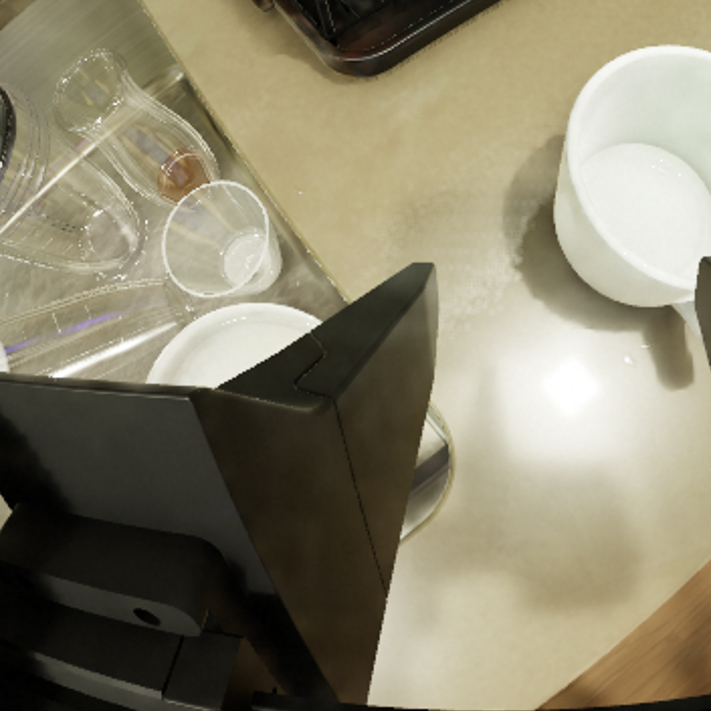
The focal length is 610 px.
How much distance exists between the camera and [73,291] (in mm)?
485

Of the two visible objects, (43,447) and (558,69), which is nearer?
(43,447)

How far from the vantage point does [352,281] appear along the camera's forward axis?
0.25 meters

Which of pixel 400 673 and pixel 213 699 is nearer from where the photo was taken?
pixel 213 699

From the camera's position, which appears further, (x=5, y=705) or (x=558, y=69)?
(x=558, y=69)

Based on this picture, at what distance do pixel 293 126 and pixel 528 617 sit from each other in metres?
0.23

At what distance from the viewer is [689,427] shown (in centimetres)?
22.4

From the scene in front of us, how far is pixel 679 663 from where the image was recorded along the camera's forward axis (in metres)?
1.02

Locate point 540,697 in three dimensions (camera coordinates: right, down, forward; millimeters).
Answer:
(68, 146, 222)

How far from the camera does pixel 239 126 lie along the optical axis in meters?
0.27

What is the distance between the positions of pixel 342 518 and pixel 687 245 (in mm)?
220

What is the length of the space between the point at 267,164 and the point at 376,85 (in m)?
0.06

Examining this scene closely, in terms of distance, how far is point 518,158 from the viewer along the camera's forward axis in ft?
0.81

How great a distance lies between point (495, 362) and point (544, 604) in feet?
0.33

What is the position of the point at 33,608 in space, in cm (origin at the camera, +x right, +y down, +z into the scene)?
(-3.1, 2.4, 5.0)

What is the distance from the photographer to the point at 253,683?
48 millimetres

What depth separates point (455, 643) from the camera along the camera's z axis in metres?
0.23
